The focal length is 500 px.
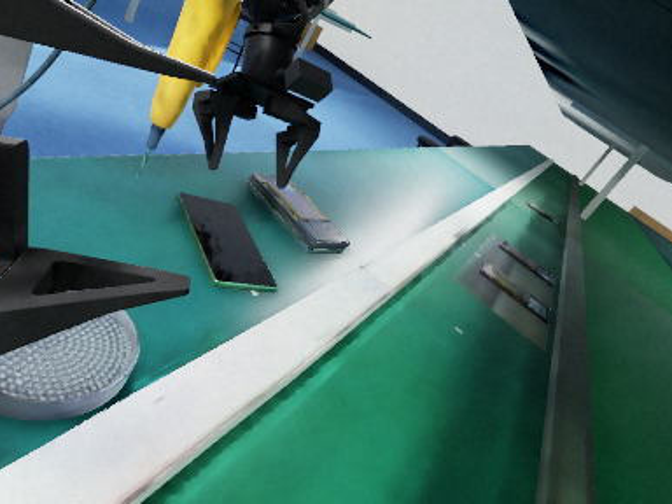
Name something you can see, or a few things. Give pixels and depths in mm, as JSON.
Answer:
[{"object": "phone housing", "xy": [298, 209], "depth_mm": 722}, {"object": "dark screwdriver cord", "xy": [49, 60], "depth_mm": 447}]

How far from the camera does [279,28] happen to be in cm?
54.0

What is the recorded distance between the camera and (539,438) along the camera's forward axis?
2.020 feet

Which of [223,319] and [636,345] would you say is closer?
[223,319]

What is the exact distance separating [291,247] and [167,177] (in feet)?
0.604

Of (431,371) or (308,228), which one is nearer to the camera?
(431,371)

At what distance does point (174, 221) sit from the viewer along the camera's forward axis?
0.576 meters

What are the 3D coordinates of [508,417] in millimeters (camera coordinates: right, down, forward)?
(216, 207, 617)

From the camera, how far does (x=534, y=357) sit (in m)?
0.812

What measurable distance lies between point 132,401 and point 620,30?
86.1 cm

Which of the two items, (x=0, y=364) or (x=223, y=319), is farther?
(x=223, y=319)

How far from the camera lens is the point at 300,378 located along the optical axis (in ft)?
1.557

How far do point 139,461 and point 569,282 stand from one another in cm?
121.9

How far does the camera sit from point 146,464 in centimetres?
31.0

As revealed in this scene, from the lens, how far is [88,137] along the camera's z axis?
2141 mm

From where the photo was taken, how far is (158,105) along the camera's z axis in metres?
0.448

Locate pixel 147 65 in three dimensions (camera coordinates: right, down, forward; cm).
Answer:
(-6.8, -6.8, 18.3)

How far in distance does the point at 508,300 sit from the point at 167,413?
2.550ft
